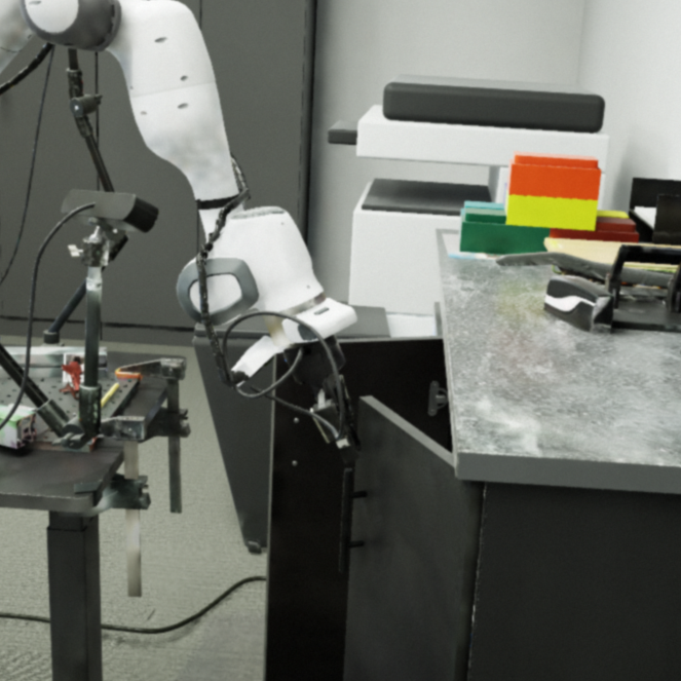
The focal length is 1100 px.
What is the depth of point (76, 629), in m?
1.654
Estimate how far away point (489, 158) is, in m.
2.892
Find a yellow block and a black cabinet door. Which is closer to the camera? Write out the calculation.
Yellow block: pixel (556, 216), depth ≈ 235.4 cm
Black cabinet door: pixel (392, 553), depth ≈ 148.3 cm
Depths: 148.3 < 235.4
Closer to the camera: black cabinet door
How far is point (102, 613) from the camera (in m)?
2.516
